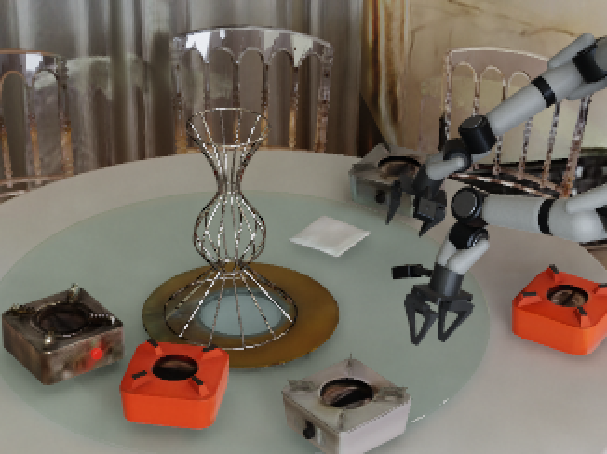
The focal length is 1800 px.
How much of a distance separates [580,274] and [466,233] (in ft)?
1.948

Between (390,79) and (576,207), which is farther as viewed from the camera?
(390,79)

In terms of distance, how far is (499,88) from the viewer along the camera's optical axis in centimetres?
492.9

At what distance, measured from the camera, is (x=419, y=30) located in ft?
15.737

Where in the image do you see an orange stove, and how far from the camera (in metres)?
(552, 311), 3.398 metres

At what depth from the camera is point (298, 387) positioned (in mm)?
3131

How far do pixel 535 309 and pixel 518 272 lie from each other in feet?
0.857

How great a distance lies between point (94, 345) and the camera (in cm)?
327.8

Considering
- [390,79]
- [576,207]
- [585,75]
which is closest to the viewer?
[576,207]

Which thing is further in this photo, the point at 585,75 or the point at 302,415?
the point at 585,75

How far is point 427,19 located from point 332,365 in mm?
1801

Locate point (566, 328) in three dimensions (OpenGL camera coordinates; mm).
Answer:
(496, -191, -3367)

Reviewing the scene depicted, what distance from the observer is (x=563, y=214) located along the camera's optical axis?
299.3 cm

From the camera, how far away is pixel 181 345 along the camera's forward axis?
326.0 centimetres

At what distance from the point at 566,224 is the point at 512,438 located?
1.394 feet

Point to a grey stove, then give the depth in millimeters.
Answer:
(354, 397), 3129 millimeters

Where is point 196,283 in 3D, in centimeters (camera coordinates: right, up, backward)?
(-21.1, -11.2, -356.8)

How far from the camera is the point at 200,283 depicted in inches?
135.04

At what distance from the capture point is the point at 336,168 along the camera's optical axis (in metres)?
4.042
